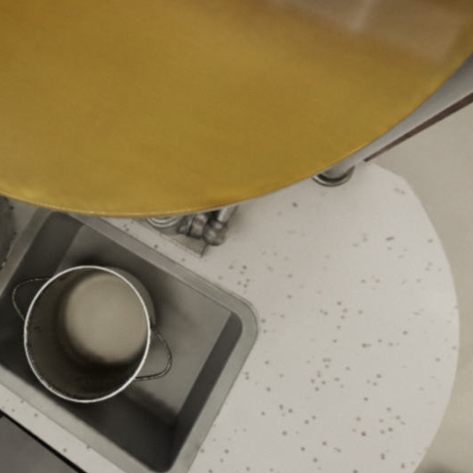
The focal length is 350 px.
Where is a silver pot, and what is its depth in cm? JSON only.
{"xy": [109, 311], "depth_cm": 40.5}
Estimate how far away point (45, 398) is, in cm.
33.3
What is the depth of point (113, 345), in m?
0.399
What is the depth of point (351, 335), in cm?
31.8
